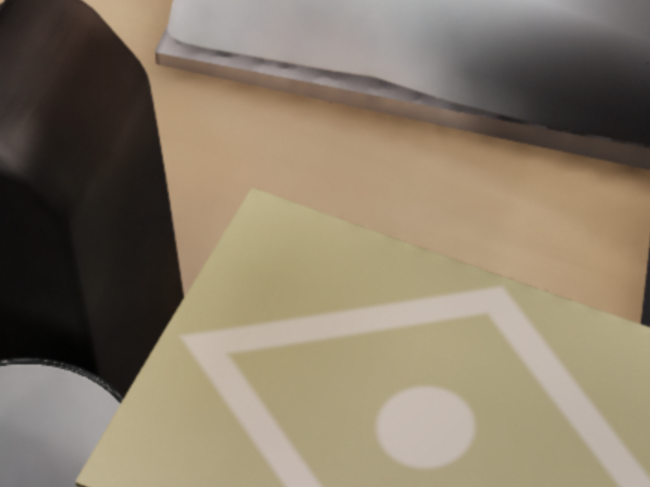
> Which is the far one, point (x=220, y=342) or point (x=574, y=138)?
point (x=574, y=138)
> What's the distance from my viewpoint to point (x=434, y=9)? [m] Just the number.
1.50
> Depth estimate for point (x=73, y=76), please. [m] Just the number.
1.33
> If you stretched a string from point (x=6, y=18) straight to point (x=574, y=138), how long would it be? [m] Just the number.
0.24
> What's the distance to point (x=6, y=18) from the camera position? [m] Just the number.
1.34
> Compute the depth of point (x=141, y=481) in camera coordinates. [m] Just the number.
1.25
